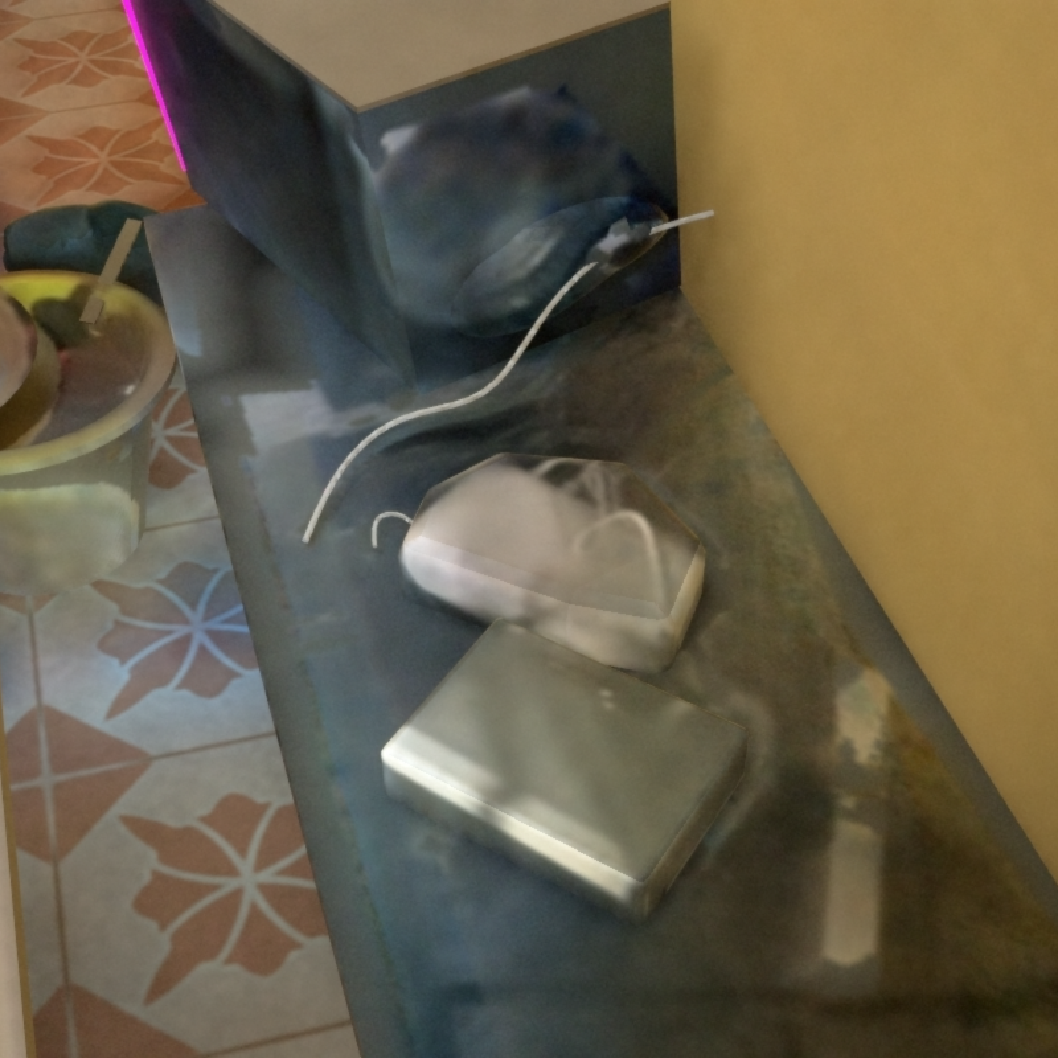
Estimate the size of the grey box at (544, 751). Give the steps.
Actual size: about 17.0 cm
Edges: (432, 692), (704, 835)
Apparent size = sqrt((704 - 432)^2 + (835 - 692)^2) = 307 px
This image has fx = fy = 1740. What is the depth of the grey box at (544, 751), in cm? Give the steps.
Distance from the camera = focal length * actual size / apparent size = 1740 * 17.0 / 307 = 96.4 cm
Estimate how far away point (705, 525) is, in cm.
113.2
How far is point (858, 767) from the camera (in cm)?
97.7
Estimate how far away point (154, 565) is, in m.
1.717
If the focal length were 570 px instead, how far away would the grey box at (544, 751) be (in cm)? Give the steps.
Distance from the camera = focal length * actual size / apparent size = 570 * 17.0 / 307 = 31.6 cm
